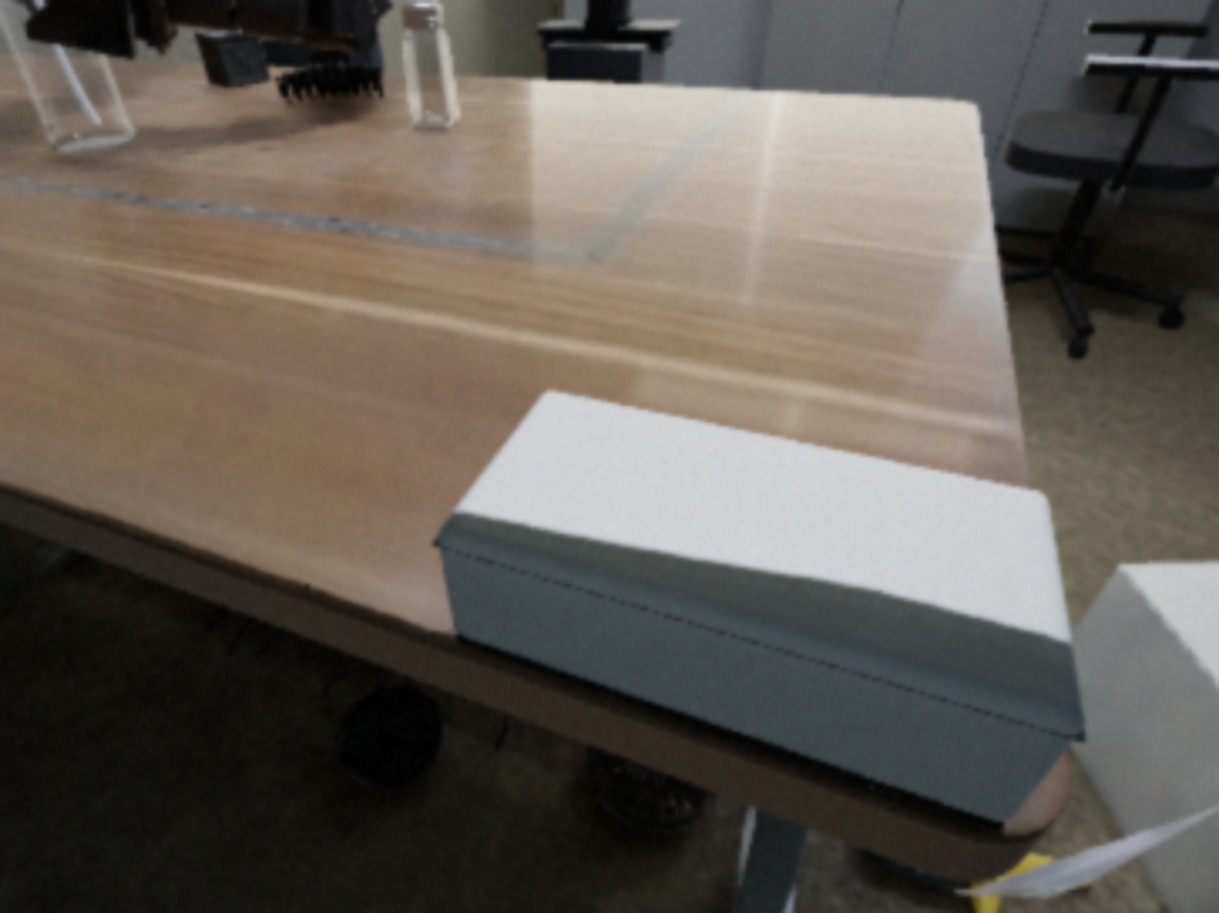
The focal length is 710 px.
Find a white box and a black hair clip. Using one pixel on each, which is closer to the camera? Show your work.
White box: at (643, 565), depth ≈ 16.6 cm
Black hair clip: at (320, 78), depth ≈ 75.6 cm
Comparison: 16.6 < 75.6
Closer: white box
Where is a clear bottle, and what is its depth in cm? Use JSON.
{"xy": [75, 85], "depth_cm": 59.8}
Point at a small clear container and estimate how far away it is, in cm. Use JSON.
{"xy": [421, 82], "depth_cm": 63.2}
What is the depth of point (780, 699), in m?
0.161
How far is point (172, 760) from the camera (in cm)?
109.2
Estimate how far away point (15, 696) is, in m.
1.191
